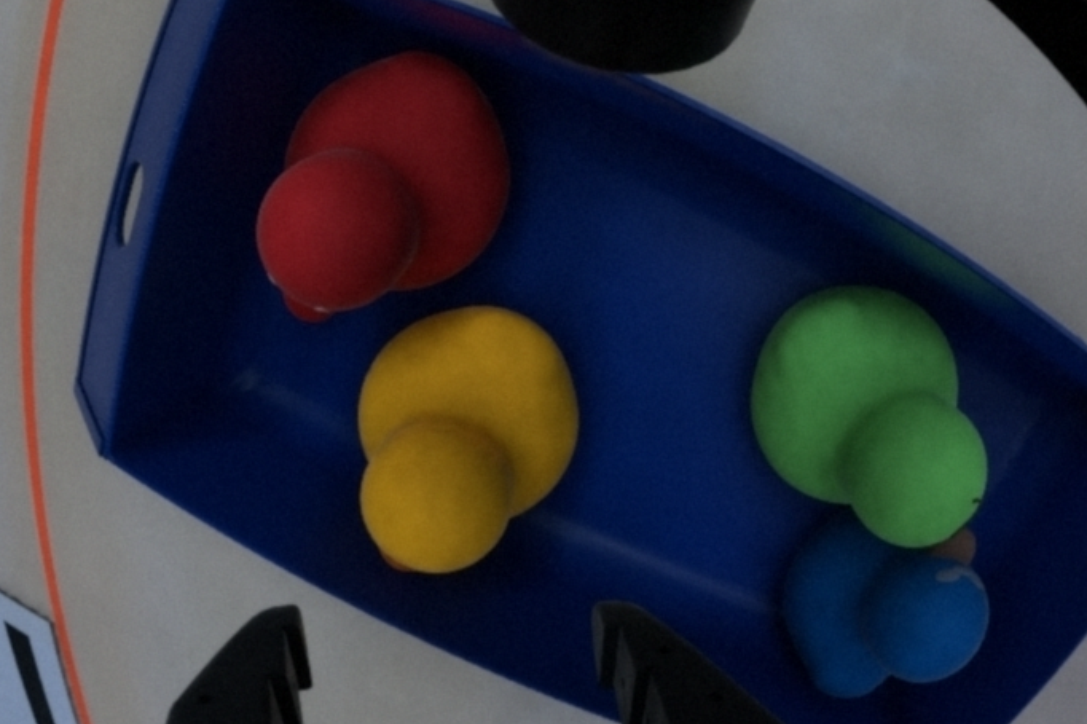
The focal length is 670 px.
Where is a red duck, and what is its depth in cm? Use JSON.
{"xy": [394, 196], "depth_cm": 10.5}
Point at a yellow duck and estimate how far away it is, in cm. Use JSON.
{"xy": [493, 429], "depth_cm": 12.2}
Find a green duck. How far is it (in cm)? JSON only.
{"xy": [888, 413], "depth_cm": 10.1}
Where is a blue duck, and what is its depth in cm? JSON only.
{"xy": [906, 619], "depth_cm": 10.1}
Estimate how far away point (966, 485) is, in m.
0.09
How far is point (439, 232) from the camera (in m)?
0.12
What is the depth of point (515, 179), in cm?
13.3
